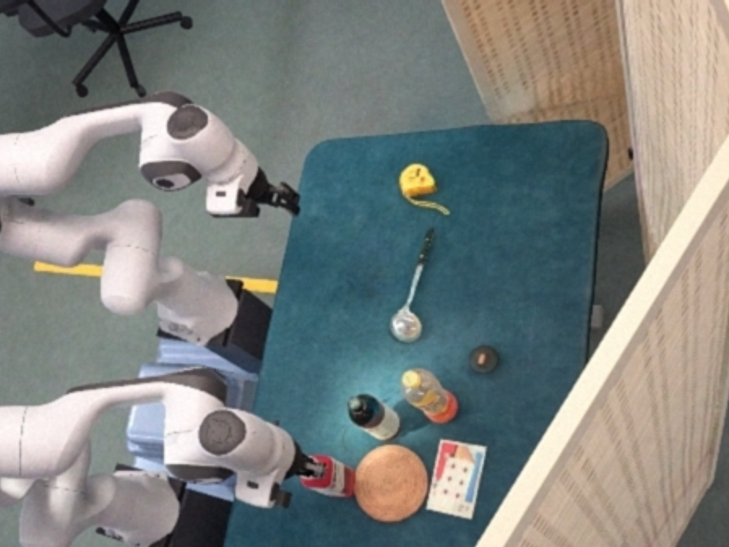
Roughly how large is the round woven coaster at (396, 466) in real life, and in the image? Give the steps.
Real span ≈ 15.8 cm
Edge pixels: (363, 511), (418, 456)
Apparent span = √((418 - 363)² + (511 - 456)²) = 78 px
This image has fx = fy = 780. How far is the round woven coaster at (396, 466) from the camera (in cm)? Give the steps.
Depth = focal length × real span / apparent span = 780 × 15.8 / 78 = 158.0 cm
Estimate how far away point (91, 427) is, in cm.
121.7
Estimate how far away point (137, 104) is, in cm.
141.1
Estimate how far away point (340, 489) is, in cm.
149.6
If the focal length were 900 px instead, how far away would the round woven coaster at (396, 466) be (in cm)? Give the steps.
Depth = focal length × real span / apparent span = 900 × 15.8 / 78 = 182.3 cm
